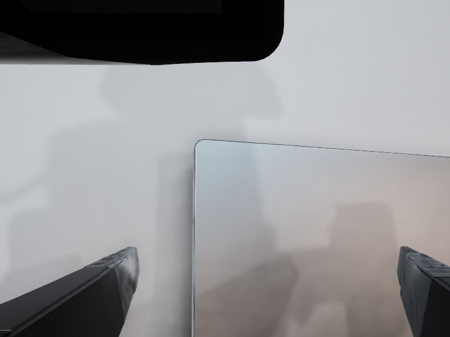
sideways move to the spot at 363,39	Right by 54 mm.
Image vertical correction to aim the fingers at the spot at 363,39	Up.
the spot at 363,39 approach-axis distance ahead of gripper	118 mm.
